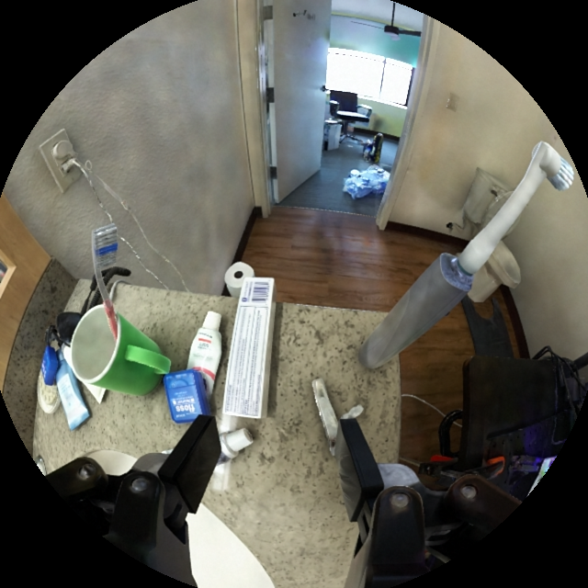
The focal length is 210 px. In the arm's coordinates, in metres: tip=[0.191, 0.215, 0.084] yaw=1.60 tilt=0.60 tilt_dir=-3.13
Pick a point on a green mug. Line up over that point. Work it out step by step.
Green mug: at (102, 357)
Spot straight below the gripper: (285, 422)
Offset right in the picture ≈ -0.204 m
Offset up in the picture ≈ 0.034 m
Picture right, in the arm's axes = (cos(yaw), sin(yaw)) = (cos(1.60), sin(1.60)) = (-0.029, 1.000)
Picture up, in the arm's axes = (-sin(yaw), cos(yaw)) = (-1.000, -0.029)
Move = offset right × picture right + offset up × picture up = -0.204 × (-0.029, 1.000) + 0.034 × (-1.000, -0.029) = (-0.028, -0.205) m
New position = tip + move = (0.191, 0.215) + (-0.028, -0.205) = (0.163, 0.010) m
Length of the move = √((-0.028)² + (-0.205)²) = 0.207 m
Lined up before the move (within 0.02 m)? 0.207 ≥ 0.02, so no
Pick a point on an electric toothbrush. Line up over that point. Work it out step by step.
Electric toothbrush: at (442, 276)
Spot straight below the gripper: (285, 422)
Offset right in the picture ≈ 0.078 m
Offset up in the picture ≈ 0.063 m
Picture right, in the arm's axes = (cos(yaw), sin(yaw)) = (cos(1.60), sin(1.60)) = (-0.029, 1.000)
Picture up, in the arm's axes = (-sin(yaw), cos(yaw)) = (-1.000, -0.029)
Move = offset right × picture right + offset up × picture up = 0.078 × (-0.029, 1.000) + 0.063 × (-1.000, -0.029) = (-0.065, 0.076) m
New position = tip + move = (0.191, 0.215) + (-0.065, 0.076) = (0.126, 0.291) m
Length of the move = √((-0.065)² + 0.076²) = 0.100 m
Lined up before the move (within 0.02 m)? 0.100 ≥ 0.02, so no
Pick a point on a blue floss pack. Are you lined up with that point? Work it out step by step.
Blue floss pack: at (188, 393)
Spot straight below the gripper: (285, 422)
Offset right in the picture ≈ -0.091 m
Offset up in the picture ≈ 0.019 m
Picture right, in the arm's axes = (cos(yaw), sin(yaw)) = (cos(1.60), sin(1.60)) = (-0.029, 1.000)
Picture up, in the arm's axes = (-sin(yaw), cos(yaw)) = (-1.000, -0.029)
Move = offset right × picture right + offset up × picture up = -0.091 × (-0.029, 1.000) + 0.019 × (-1.000, -0.029) = (-0.016, -0.092) m
New position = tip + move = (0.191, 0.215) + (-0.016, -0.092) = (0.175, 0.123) m
Length of the move = √((-0.016)² + (-0.092)²) = 0.093 m
Lined up (within 0.02 m)? 0.093 ≥ 0.02, so no
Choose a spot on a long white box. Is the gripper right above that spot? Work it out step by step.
Long white box: at (260, 310)
Spot straight below the gripper: (285, 422)
Offset right in the picture ≈ -0.026 m
Offset up in the picture ≈ 0.106 m
Picture right, in the arm's axes = (cos(yaw), sin(yaw)) = (cos(1.60), sin(1.60)) = (-0.029, 1.000)
Picture up, in the arm's axes = (-sin(yaw), cos(yaw)) = (-1.000, -0.029)
Move = offset right × picture right + offset up × picture up = -0.026 × (-0.029, 1.000) + 0.106 × (-1.000, -0.029) = (-0.105, -0.029) m
New position = tip + move = (0.191, 0.215) + (-0.105, -0.029) = (0.086, 0.186) m
Length of the move = √((-0.105)² + (-0.029)²) = 0.109 m
Lined up (within 0.02 m)? 0.109 ≥ 0.02, so no
